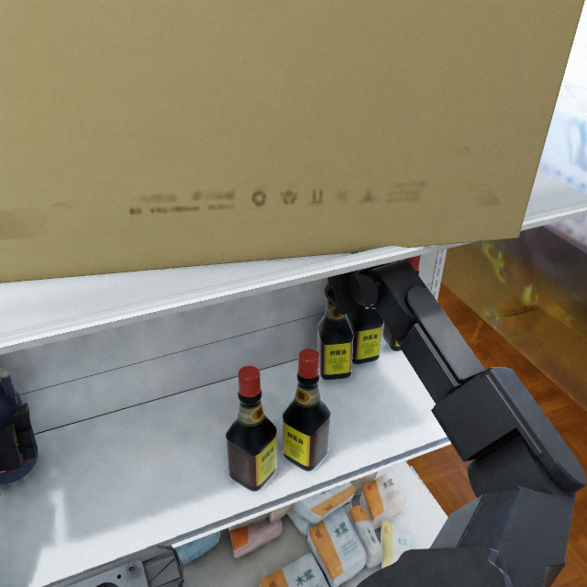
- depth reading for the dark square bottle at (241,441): 0.839 m
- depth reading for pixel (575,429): 2.195 m
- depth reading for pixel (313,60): 0.545 m
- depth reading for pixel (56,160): 0.554 m
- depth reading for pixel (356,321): 1.085 m
